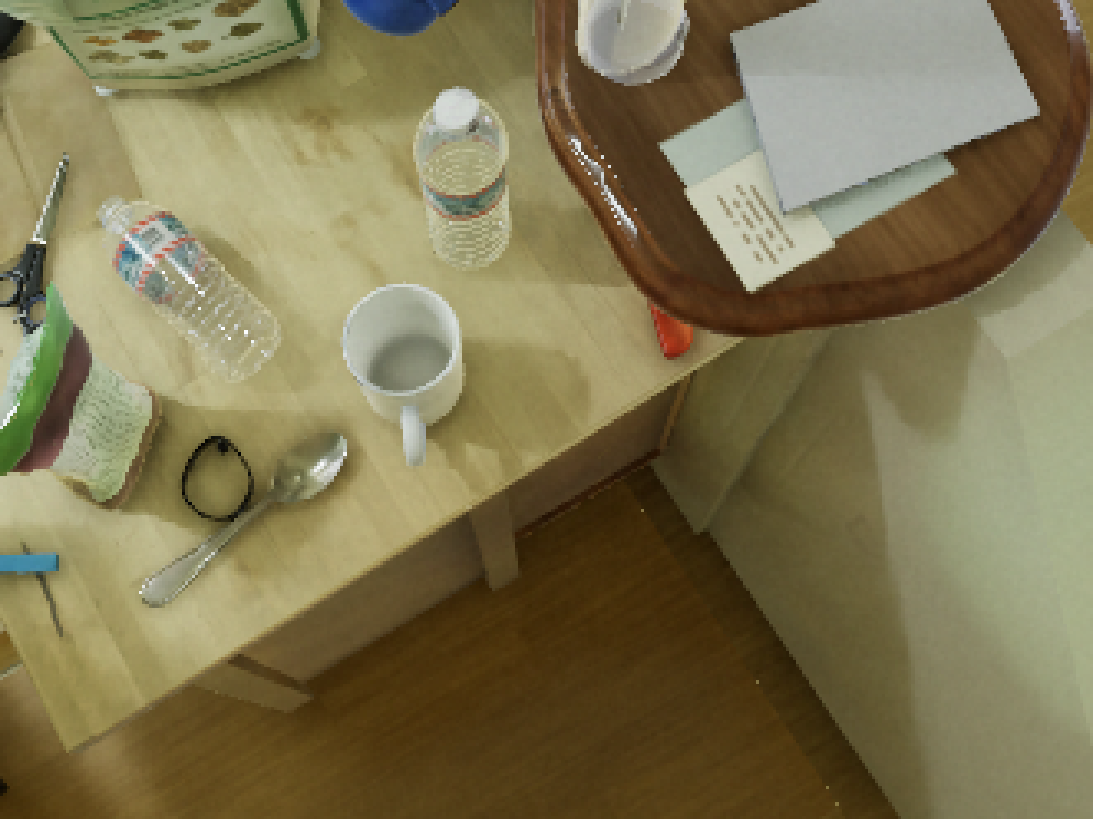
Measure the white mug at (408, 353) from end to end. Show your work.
Actual size ≈ 10.5 cm
Edges: (370, 294), (447, 412)
Apparent size = √((447 − 370)² + (412 − 294)²) = 141 px
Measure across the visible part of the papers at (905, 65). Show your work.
Actual size ≈ 16.6 cm
Edges: (756, 125), (1000, 28)
Apparent size = √((1000 − 756)² + (125 − 28)²) = 263 px
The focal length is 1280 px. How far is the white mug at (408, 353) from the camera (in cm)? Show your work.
Distance = focal length × actual size ÷ apparent size = 1280 × 10.5 ÷ 141 = 95.3 cm
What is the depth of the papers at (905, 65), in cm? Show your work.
Distance = focal length × actual size ÷ apparent size = 1280 × 16.6 ÷ 263 = 80.8 cm
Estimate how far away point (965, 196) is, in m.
0.794
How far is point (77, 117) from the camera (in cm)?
106.2
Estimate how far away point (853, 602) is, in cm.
138.0
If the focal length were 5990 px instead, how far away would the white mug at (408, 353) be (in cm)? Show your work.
Distance = focal length × actual size ÷ apparent size = 5990 × 10.5 ÷ 141 = 446.1 cm
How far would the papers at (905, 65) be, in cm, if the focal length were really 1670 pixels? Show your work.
Distance = focal length × actual size ÷ apparent size = 1670 × 16.6 ÷ 263 = 105.4 cm
